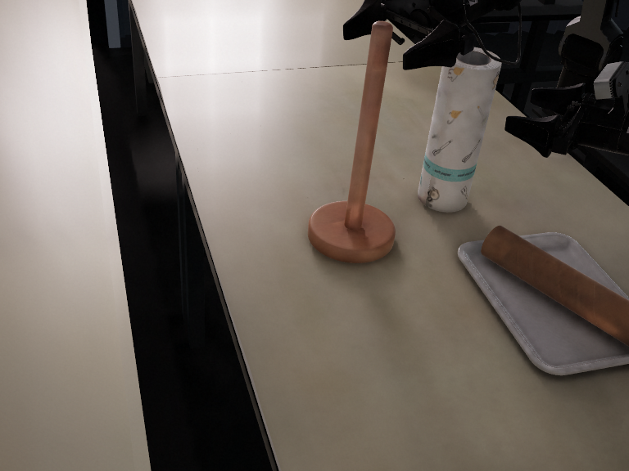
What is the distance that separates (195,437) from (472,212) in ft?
2.922

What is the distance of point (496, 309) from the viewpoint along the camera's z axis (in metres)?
0.919

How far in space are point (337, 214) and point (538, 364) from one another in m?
0.362

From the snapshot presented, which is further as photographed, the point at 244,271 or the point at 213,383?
the point at 213,383

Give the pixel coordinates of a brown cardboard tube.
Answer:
(610, 318)

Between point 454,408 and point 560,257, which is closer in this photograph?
point 454,408

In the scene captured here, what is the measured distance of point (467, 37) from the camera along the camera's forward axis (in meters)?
0.846

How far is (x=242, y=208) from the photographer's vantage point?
1074 mm

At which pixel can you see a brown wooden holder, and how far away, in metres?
(337, 230), 1.014 metres

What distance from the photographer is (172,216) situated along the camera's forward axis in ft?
7.575

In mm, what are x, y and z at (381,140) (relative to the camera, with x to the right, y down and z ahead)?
(123, -175, 1285)

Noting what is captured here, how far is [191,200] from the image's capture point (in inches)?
43.71

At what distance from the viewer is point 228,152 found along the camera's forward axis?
1205 millimetres

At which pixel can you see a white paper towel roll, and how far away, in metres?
(463, 144), 1.035 metres

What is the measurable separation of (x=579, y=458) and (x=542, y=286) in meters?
0.256

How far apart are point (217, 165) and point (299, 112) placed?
0.253m

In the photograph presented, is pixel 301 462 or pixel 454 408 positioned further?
pixel 454 408

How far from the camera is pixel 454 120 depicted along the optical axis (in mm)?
1014

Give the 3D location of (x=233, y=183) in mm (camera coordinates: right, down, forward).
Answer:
(-131, -84, 1129)

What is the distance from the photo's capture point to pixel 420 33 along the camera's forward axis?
90.4 cm
